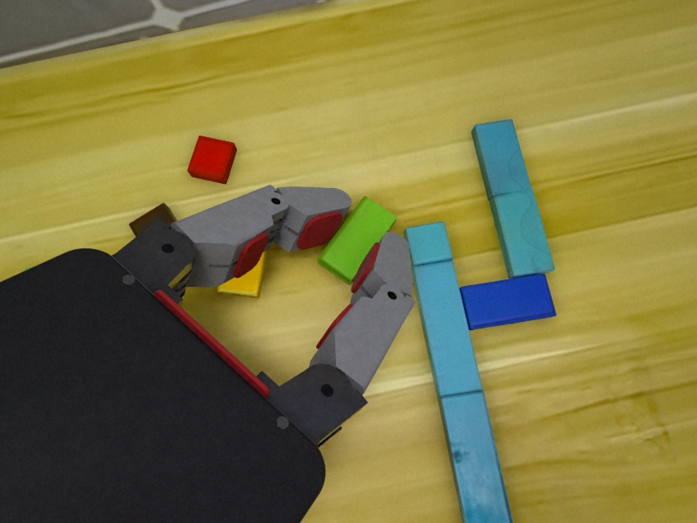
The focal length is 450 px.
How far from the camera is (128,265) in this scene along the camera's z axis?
0.20m

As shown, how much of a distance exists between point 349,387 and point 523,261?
0.18 metres

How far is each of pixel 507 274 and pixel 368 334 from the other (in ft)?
0.47

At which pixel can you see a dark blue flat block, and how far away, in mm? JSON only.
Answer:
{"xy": [487, 312], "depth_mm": 310}

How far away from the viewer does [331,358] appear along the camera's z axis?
217 mm

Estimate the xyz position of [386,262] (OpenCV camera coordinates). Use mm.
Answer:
(23, 1, 276)

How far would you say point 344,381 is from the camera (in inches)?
8.10

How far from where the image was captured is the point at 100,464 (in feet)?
0.47

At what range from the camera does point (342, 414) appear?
0.19 m

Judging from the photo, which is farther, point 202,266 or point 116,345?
point 202,266

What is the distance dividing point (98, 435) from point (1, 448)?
1.06 inches

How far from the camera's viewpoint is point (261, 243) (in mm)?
254

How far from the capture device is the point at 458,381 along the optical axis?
0.982 feet

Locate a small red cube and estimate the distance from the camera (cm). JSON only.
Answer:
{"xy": [217, 155], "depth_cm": 33.4}

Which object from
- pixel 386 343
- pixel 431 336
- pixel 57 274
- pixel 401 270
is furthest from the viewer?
pixel 431 336

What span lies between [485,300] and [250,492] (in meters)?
0.21

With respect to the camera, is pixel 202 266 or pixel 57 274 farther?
pixel 202 266

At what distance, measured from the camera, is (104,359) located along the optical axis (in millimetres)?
164

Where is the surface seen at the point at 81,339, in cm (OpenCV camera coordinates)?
(-10.1, 3.0, 16.6)

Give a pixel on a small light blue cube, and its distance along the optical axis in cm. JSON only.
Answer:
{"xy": [429, 244], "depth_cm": 32.1}

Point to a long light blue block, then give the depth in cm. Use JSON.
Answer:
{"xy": [440, 331], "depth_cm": 30.7}
